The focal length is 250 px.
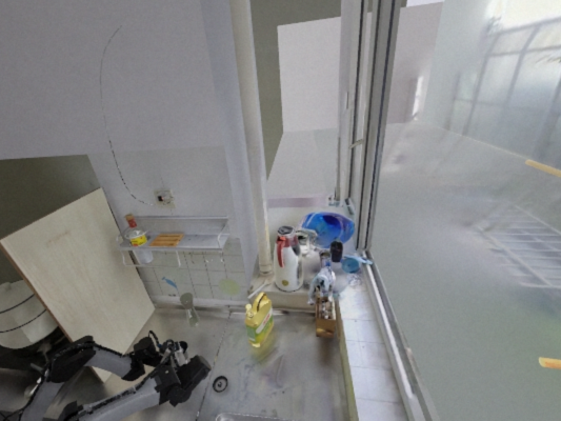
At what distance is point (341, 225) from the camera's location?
1.50 meters

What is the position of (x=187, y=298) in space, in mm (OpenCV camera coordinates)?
(-456, 441, 1188)

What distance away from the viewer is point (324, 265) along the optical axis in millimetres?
1300

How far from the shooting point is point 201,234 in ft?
3.65

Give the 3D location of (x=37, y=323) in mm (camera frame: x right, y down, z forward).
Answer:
(-1089, 515, 1031)

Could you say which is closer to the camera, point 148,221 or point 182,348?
point 182,348

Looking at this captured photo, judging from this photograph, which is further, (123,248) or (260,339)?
(260,339)

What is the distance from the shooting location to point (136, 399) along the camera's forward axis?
626 millimetres

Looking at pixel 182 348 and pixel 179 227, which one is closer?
pixel 182 348

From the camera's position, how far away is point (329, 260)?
4.246 ft

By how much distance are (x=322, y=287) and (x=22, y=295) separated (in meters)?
1.33

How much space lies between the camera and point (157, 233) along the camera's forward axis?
1139mm

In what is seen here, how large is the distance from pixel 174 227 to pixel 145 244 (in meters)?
0.14

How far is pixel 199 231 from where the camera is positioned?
1105 mm

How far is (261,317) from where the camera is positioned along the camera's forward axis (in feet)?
3.61

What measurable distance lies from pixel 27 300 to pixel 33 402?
1.448 feet

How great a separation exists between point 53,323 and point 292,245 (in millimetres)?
1183
